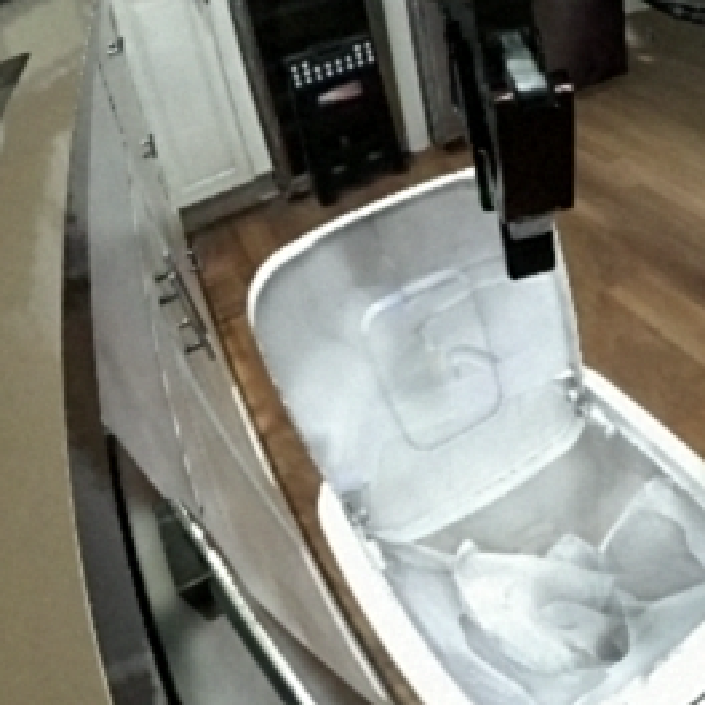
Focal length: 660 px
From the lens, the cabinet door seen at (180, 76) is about 186.6 cm away.
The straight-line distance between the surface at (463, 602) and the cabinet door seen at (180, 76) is 172.5 cm.
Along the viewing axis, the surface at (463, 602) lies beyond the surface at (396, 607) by 13.3 cm.
